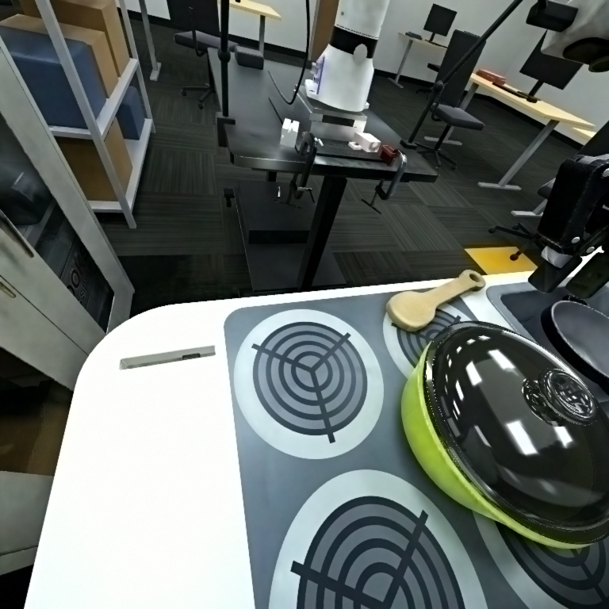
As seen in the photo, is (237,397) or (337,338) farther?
(337,338)

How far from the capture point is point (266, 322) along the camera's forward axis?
0.21 meters

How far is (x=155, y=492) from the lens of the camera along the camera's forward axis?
135 mm

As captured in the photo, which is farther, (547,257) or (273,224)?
(273,224)

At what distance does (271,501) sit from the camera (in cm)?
14.3

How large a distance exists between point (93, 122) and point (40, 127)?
521 mm

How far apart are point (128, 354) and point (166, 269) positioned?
4.209 feet

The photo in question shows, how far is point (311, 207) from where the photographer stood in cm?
146.5

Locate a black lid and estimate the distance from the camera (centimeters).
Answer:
(489, 376), 14.1 centimeters

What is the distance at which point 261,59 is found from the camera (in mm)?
1094

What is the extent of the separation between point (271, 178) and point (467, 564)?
67.52 inches

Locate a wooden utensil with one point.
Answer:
(423, 304)

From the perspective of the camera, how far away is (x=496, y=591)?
0.14m

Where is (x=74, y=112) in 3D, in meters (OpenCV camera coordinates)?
(-0.940, -0.785, 1.019)

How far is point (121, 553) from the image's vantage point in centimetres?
12.0

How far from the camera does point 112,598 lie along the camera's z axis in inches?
4.39

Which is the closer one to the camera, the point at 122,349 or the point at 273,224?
the point at 122,349

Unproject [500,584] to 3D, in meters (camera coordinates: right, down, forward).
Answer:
(0.111, 0.158, 0.141)

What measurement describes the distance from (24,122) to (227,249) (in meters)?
0.92
